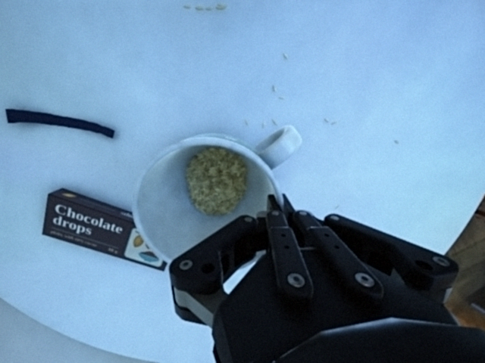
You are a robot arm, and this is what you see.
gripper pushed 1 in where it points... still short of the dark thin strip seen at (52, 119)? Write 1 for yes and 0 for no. 1
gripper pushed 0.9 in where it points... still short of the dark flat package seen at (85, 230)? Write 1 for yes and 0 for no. 1
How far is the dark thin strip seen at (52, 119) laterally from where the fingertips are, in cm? left: 23.8
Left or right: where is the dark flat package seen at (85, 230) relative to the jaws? left
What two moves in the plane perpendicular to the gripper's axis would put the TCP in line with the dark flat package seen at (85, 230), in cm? left: 22.5 and down: 5.9
